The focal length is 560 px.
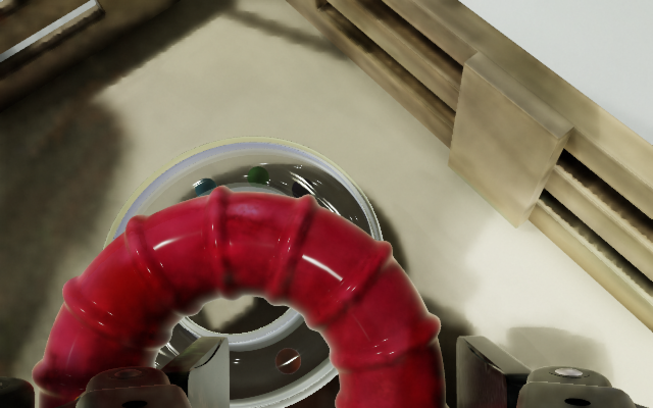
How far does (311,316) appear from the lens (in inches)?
4.90

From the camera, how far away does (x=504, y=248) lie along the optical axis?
170mm

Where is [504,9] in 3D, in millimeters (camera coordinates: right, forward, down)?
(68, 214, -74)

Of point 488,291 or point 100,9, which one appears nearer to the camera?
point 488,291

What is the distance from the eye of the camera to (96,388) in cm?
7.8

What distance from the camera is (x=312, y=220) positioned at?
0.124 m

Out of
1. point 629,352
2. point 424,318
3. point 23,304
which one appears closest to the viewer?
point 424,318

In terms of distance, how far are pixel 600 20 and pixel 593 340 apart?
4.72 inches

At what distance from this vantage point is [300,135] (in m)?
0.196

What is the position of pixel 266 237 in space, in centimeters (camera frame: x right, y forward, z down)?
(-1.3, 12.0, 0.7)

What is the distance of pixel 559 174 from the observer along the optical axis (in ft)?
0.475

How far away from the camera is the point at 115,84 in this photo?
0.215m

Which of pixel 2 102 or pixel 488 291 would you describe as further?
pixel 2 102

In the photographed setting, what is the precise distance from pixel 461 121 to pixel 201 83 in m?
0.102

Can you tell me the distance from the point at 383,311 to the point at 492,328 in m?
0.055

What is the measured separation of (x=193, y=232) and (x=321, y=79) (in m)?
0.103

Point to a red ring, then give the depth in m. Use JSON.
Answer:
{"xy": [275, 245], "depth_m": 0.120}

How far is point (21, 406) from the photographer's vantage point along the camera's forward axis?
7.9cm
